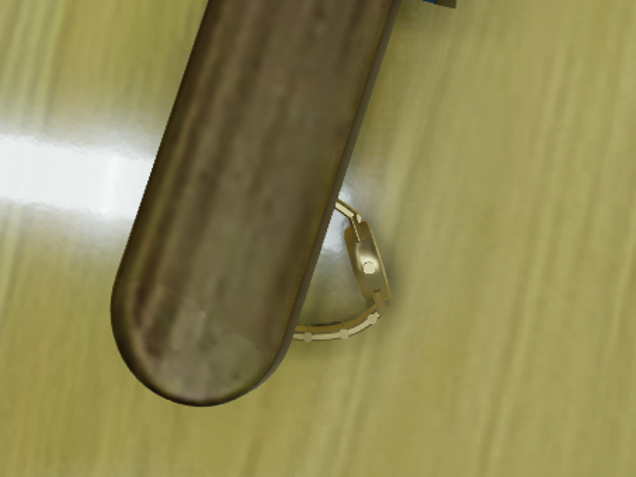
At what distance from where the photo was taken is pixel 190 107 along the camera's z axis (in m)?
0.224

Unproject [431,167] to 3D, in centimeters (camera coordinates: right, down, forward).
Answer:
(3.9, -2.5, 29.5)

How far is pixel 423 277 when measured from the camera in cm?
29.9

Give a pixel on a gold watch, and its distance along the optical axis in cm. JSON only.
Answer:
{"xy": [379, 292], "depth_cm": 27.7}

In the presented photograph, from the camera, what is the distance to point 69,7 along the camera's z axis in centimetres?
27.8

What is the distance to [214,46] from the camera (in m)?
0.223

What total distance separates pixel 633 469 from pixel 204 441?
0.482 feet

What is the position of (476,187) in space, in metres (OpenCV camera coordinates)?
(0.054, -0.018, 0.298)

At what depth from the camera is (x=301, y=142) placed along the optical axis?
21.7 cm

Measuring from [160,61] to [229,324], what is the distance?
0.108 meters

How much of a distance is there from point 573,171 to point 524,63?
0.135ft

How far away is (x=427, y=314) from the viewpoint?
0.300 metres

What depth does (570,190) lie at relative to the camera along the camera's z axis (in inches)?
11.84

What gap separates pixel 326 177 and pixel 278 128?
0.71 inches

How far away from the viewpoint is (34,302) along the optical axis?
287mm
